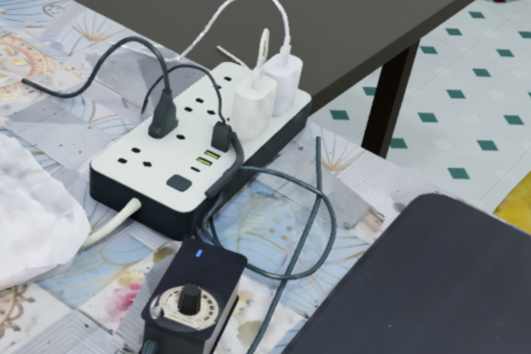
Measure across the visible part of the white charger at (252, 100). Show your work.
True span ≈ 7.3 cm
Edge pixels: (245, 141), (261, 58)
Span in pixels = √((261 - 245)² + (141 - 58)²) = 85 px
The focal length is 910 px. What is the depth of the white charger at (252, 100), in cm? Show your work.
Depth = focal length · true span / span in pixels = 910 · 7.3 / 85 = 78.2 cm
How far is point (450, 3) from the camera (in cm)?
112.2
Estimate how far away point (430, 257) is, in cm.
72.4
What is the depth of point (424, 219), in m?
0.76
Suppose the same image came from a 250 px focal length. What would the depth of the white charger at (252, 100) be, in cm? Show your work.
Depth = focal length · true span / span in pixels = 250 · 7.3 / 85 = 21.5 cm
